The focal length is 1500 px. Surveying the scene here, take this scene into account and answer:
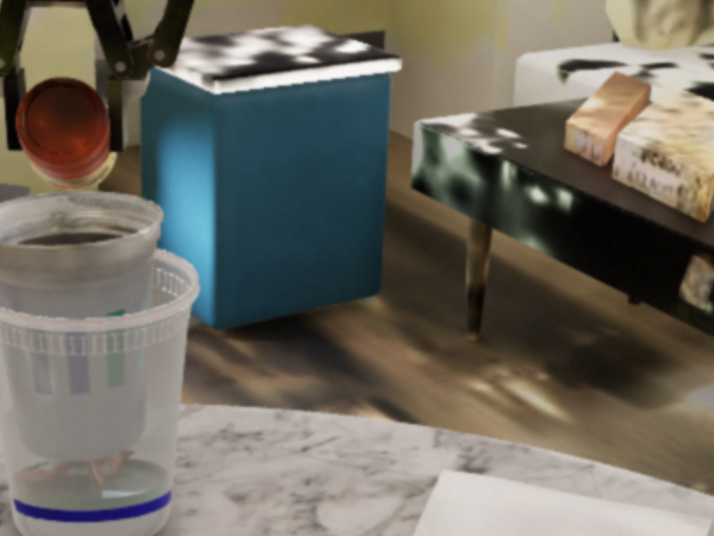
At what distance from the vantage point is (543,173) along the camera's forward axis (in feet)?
8.459

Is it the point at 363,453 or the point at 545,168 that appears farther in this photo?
the point at 545,168

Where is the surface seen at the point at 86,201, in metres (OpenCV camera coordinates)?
(-0.146, -0.036, 0.807)

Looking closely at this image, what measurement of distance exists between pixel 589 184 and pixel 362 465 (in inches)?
67.33

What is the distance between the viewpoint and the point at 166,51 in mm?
704

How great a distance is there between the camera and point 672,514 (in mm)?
841

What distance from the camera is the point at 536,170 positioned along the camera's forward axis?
259.6 centimetres

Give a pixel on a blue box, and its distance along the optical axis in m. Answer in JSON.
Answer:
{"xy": [212, 82], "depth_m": 2.714}

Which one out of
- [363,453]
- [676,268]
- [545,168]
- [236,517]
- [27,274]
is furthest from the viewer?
[545,168]

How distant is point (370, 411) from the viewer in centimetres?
264.2

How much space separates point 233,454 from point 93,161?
0.793 ft

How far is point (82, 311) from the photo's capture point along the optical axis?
0.736 metres

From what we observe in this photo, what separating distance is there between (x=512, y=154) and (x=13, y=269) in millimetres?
2010

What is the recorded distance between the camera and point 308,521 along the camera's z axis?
82.2 cm

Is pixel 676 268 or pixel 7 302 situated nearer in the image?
pixel 7 302

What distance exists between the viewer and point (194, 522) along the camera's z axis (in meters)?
0.815

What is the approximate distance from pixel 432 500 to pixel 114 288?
0.227m

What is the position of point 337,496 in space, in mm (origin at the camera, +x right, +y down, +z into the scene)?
(-11, 129, 849)
